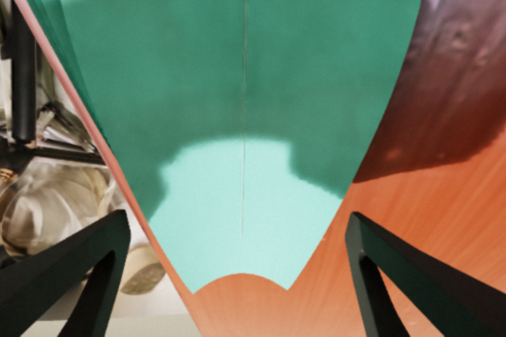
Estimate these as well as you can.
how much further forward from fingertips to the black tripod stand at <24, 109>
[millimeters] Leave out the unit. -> 317
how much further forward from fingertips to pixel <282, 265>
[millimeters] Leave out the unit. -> 17
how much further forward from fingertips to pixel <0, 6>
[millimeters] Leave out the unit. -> 308
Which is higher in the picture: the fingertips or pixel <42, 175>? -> pixel <42, 175>
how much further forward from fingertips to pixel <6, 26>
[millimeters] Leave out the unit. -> 308
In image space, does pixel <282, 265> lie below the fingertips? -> yes
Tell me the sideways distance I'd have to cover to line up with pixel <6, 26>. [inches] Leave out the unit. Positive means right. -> -10.7
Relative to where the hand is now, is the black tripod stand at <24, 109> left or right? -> left
